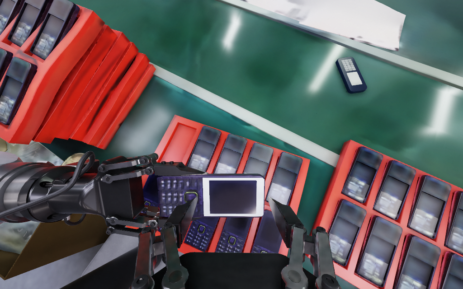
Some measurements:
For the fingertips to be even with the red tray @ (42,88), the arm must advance 13.8 centimeters.
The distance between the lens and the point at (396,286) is 29.9 centimeters.
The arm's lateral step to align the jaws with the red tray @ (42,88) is 36.6 centimeters left.
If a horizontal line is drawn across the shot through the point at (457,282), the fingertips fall above it.
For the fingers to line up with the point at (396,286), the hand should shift 32.0 centimeters right.
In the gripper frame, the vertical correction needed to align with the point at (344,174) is 3.6 centimeters down.
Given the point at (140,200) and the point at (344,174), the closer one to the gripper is the point at (140,200).
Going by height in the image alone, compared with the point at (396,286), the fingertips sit higher.
